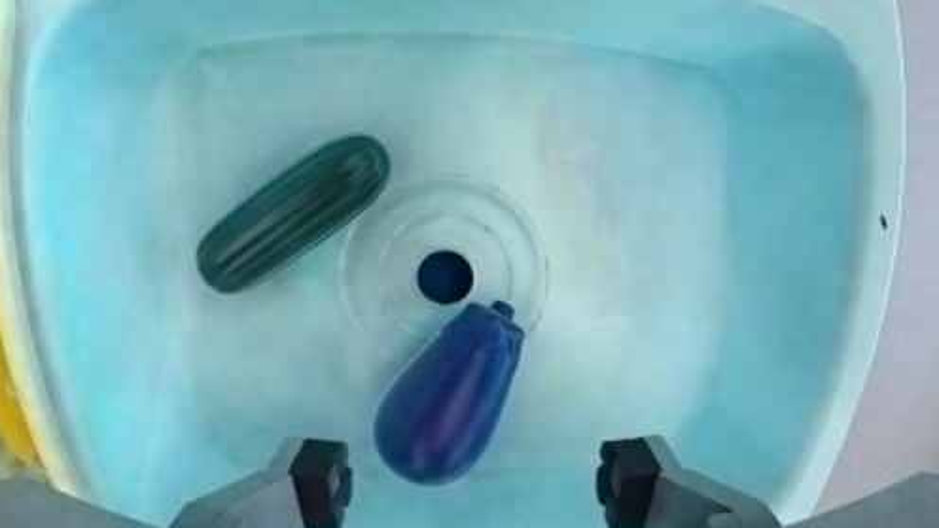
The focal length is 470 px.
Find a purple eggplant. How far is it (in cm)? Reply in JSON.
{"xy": [459, 419], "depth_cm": 11.9}
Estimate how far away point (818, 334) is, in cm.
11.0
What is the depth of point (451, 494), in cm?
15.0
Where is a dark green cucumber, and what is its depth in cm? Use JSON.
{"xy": [269, 246], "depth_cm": 11.6}
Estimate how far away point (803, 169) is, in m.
0.116
